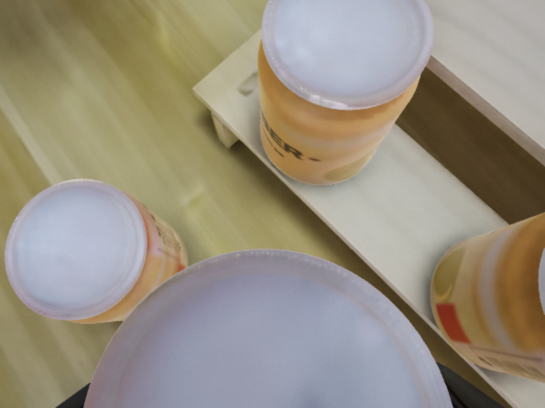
The arm's lateral step to align the jaws with the orange jar at pixel column 346, row 54 is 27 mm right.
Only counting the approach direction, the orange jar at pixel column 346, row 54 is forward of the fingertip plane by 89 mm.
In my own camera frame, to point at the orange jar at pixel column 346, row 54 I have to go up.
